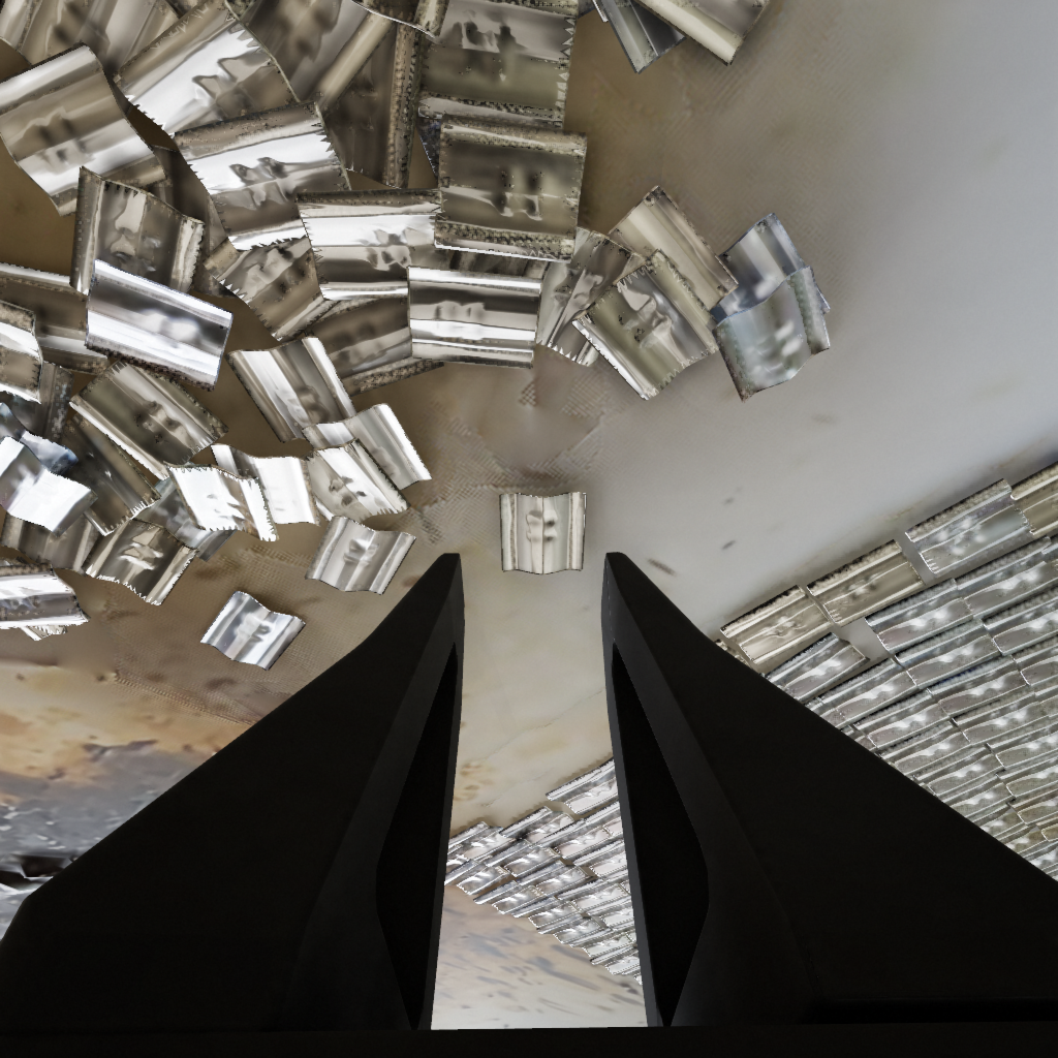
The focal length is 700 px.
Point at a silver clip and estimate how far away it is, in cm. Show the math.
Pixel: (657, 300)
Endpoints: (606, 361), (695, 292)
Size in the image = √((695 − 606)² + (361 − 292)²) = 113 px
Physical size ≈ 1.5 cm
Depth = focal length × physical size ÷ size in the image = 700 × 1.5 ÷ 113 = 9.3 cm
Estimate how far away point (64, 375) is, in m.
0.10
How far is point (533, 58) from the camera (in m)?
0.08
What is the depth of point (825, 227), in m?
0.10
